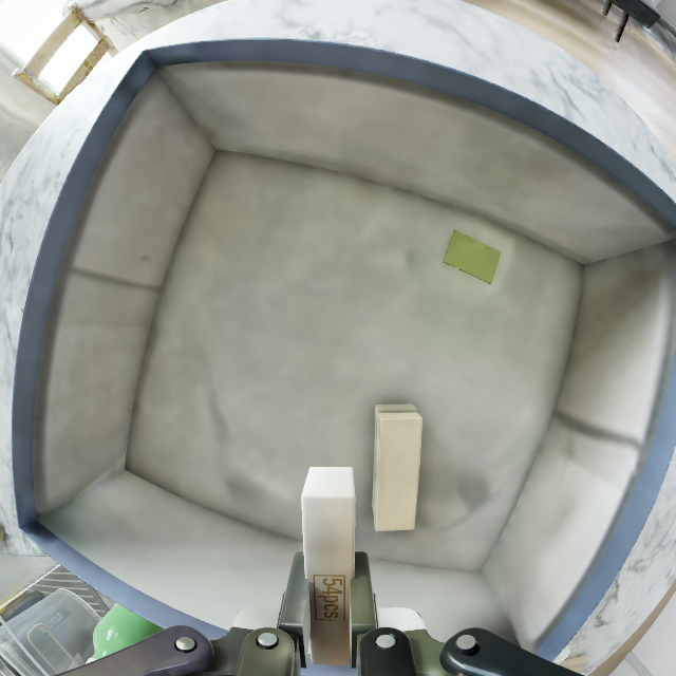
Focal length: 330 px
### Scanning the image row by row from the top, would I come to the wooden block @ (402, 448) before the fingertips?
Yep

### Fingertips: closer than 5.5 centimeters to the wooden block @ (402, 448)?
Nope

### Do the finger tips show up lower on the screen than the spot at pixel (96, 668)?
Nope

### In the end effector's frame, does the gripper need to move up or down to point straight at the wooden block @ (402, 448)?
Up

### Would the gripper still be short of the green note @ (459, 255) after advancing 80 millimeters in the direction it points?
Yep

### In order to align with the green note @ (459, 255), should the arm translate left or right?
Right

